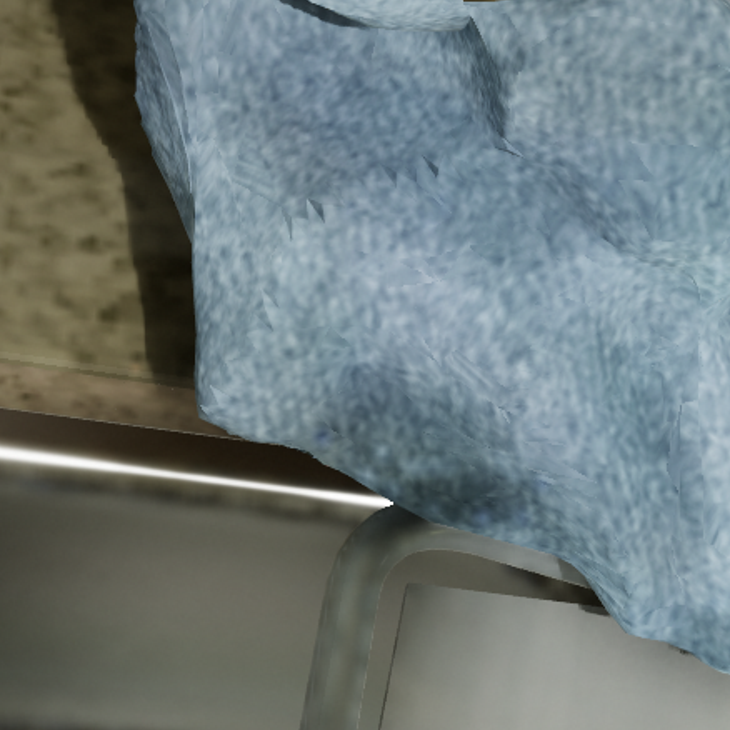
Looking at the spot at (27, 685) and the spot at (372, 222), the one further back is the spot at (27, 685).
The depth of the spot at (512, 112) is 29.7 cm.
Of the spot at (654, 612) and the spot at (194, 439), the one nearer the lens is the spot at (654, 612).
